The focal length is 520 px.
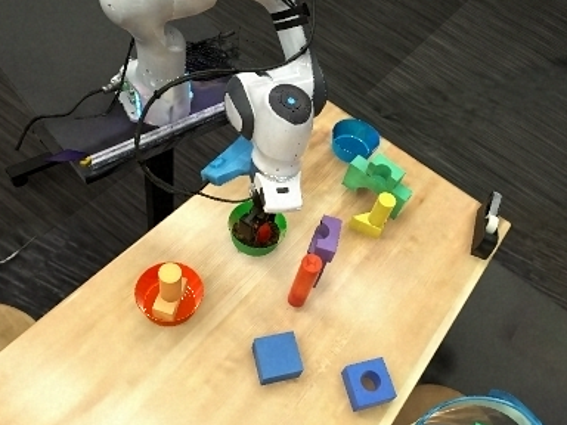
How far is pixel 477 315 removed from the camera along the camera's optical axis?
87.74 inches

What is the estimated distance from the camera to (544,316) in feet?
7.485

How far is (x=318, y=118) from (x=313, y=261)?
0.547 metres

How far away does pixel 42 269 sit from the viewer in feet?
6.659

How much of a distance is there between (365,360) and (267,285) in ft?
0.788

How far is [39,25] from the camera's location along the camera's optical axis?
1.512 metres

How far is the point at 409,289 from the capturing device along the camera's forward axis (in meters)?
1.083

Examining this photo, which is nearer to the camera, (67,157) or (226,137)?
(67,157)

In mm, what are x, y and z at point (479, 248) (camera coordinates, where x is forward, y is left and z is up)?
(1140, -443, -82)

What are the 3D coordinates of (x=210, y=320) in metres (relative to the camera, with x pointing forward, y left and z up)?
(0.971, 0.135, -0.204)

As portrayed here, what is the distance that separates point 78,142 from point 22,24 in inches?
18.38

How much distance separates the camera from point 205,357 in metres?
0.929

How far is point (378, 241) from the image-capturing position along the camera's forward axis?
45.05 inches

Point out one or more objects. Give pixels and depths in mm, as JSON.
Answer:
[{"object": "blue bowl", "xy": [356, 139], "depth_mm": 1314}, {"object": "blue block", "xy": [272, 354], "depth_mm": 912}, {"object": "black tape dispenser", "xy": [489, 233], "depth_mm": 1132}, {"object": "red cylinder block", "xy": [306, 266], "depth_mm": 895}]

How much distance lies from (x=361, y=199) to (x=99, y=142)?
0.656m

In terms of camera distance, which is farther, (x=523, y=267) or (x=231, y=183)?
(x=523, y=267)

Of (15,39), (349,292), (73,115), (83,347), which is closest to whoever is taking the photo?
(83,347)

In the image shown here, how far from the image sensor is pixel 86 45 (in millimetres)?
1501
